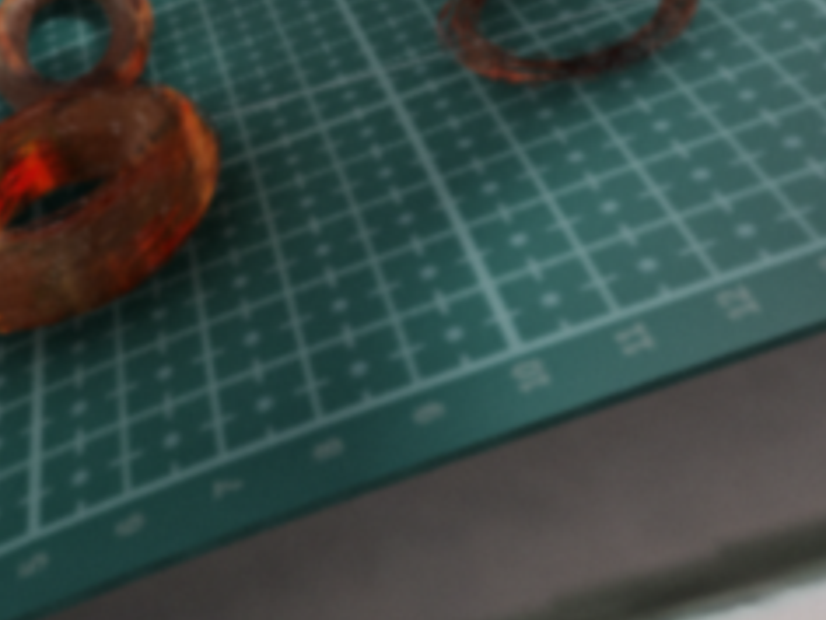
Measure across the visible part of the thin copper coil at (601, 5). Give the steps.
True size ≈ 3.2 cm
Edges: (455, 12), (695, 2)
Apparent size = √((695 − 455)² + (12 − 2)²) = 240 px
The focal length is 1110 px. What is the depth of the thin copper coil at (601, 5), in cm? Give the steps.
Distance from the camera = focal length × true size / apparent size = 1110 × 3.2 / 240 = 14.8 cm
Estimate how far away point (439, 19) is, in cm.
15.7
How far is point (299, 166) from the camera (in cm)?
14.5
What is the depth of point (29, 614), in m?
0.108
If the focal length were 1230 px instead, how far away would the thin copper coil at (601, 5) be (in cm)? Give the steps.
Distance from the camera = focal length × true size / apparent size = 1230 × 3.2 / 240 = 16.4 cm
